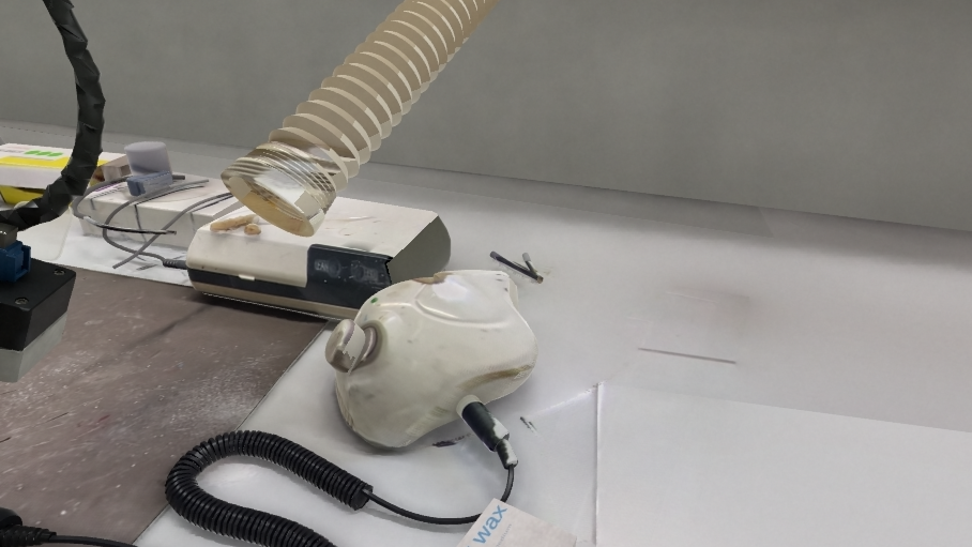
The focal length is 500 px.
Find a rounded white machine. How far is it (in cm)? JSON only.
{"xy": [423, 378], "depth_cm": 34.1}
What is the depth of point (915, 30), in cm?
68.6
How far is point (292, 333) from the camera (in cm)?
43.8
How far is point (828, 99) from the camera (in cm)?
73.6
